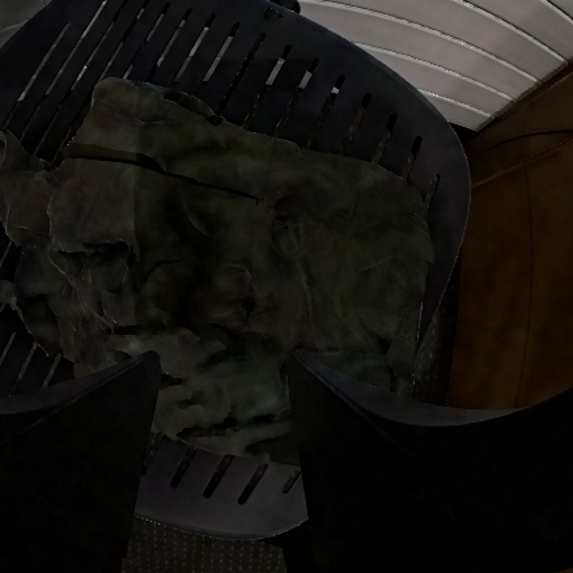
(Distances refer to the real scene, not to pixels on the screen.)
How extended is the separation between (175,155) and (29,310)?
155 mm

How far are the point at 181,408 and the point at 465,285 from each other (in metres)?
0.642

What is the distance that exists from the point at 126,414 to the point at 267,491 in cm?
18.0

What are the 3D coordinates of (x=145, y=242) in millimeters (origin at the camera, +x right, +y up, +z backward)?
(-68, 22, -153)

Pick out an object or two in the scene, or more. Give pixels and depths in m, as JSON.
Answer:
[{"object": "black office armchair", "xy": [436, 145], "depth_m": 0.239}]

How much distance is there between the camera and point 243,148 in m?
0.176

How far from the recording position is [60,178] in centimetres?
14.7

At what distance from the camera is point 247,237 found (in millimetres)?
157

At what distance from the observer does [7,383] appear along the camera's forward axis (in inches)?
7.66

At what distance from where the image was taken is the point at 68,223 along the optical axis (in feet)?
0.535

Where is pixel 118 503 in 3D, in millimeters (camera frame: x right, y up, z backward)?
(-41, -55, -65)

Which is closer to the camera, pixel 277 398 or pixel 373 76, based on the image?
pixel 277 398

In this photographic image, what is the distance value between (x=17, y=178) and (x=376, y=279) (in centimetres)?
25.3

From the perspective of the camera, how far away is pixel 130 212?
0.147m

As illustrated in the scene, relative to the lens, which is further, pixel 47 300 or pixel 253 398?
pixel 47 300

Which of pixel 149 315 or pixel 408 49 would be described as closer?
pixel 149 315

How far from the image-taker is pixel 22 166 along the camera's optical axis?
0.584 feet

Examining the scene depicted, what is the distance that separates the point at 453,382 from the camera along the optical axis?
628mm
